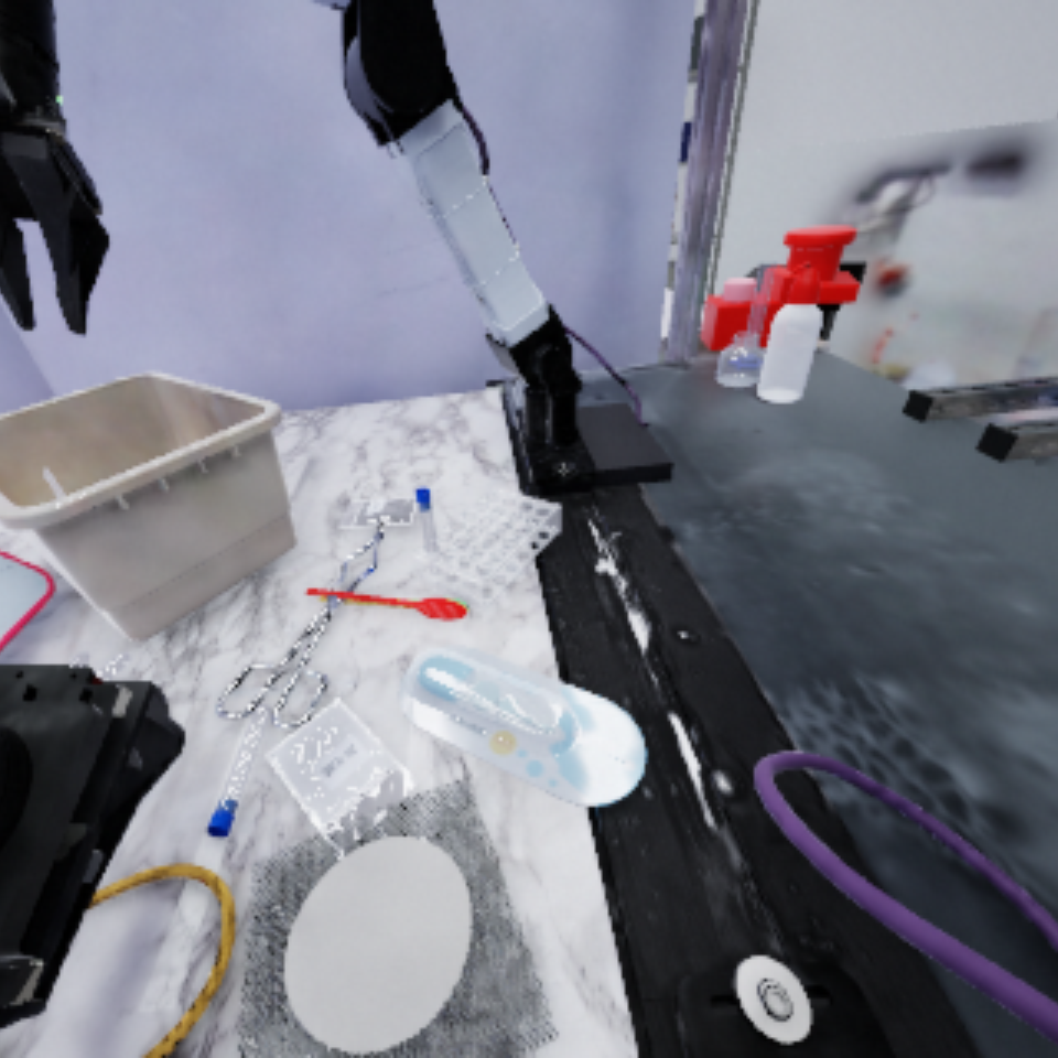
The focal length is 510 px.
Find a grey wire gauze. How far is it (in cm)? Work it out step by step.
Location: (385, 907)
Edge pixels: (241, 1003), (513, 909)
Size in the image = √((513 − 241)² + (1003 − 909)²) = 288 px
Physical size ≈ 12.5 cm
Depth = focal length × physical size ÷ size in the image = 510 × 12.5 ÷ 288 = 22.1 cm
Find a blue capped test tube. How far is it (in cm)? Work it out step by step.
Location: (243, 765)
Edge pixels: (226, 809), (263, 704)
Size in the image = √((263 − 226)² + (809 − 704)²) = 111 px
Physical size ≈ 6.7 cm
Depth = focal length × physical size ÷ size in the image = 510 × 6.7 ÷ 111 = 30.8 cm
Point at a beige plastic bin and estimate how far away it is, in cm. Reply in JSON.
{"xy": [133, 507], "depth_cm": 38.0}
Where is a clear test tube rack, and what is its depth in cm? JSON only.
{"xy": [464, 583], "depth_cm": 41.7}
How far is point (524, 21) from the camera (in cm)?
64.7
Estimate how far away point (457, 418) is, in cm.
77.2
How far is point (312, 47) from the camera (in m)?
0.65
